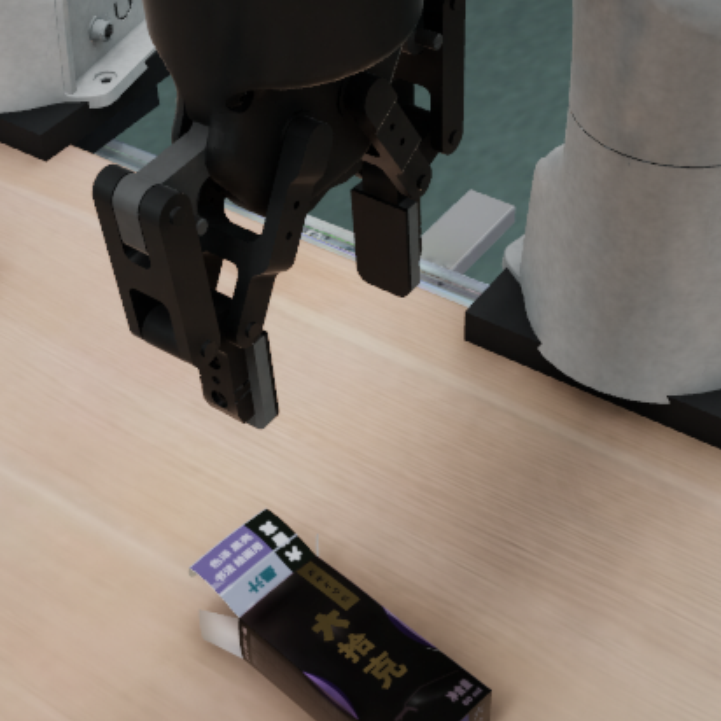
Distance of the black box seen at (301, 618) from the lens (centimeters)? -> 65.5 cm
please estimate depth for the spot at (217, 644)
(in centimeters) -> 67.9 cm
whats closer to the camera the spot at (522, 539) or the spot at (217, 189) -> The spot at (217, 189)
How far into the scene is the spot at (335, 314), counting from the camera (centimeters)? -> 85.3 cm
